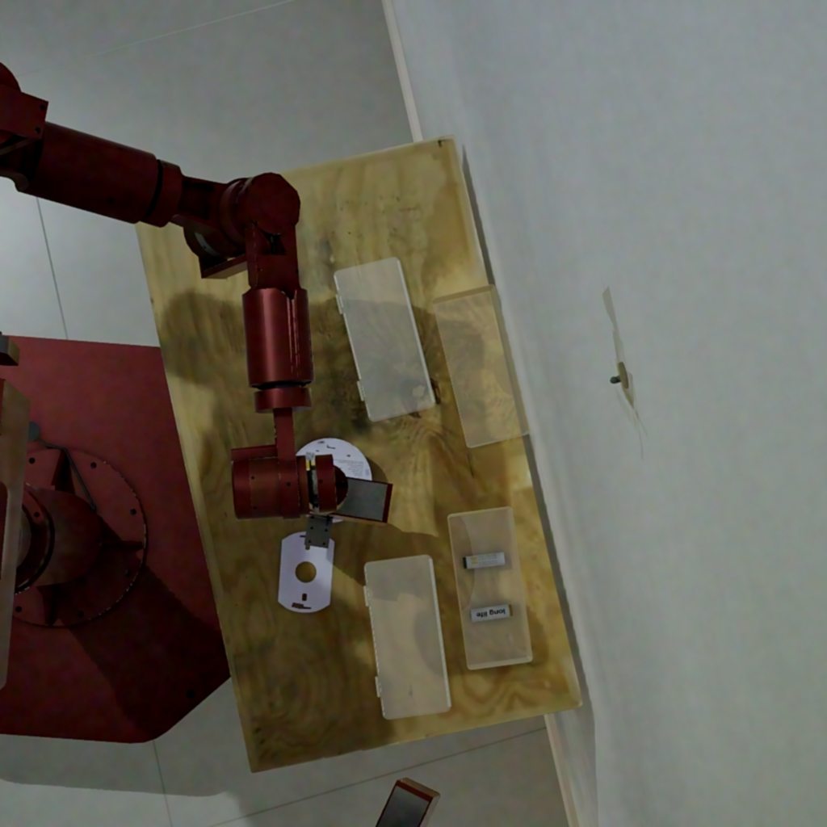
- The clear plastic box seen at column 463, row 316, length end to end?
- roughly 18 centimetres
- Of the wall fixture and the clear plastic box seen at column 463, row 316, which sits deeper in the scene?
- the clear plastic box
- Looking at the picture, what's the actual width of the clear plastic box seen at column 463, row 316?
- roughly 8 centimetres
